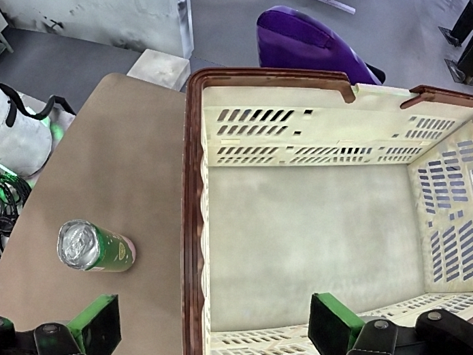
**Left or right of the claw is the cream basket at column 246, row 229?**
right

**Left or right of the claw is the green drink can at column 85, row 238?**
left

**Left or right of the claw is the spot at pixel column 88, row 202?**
left

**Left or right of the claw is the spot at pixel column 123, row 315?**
left

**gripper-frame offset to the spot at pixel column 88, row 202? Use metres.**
0.194 to the left, then 0.042 up, then 0.267 forward

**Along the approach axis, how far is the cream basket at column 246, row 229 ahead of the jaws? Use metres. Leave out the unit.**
0.249

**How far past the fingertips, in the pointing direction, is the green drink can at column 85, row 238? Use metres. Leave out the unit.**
0.124

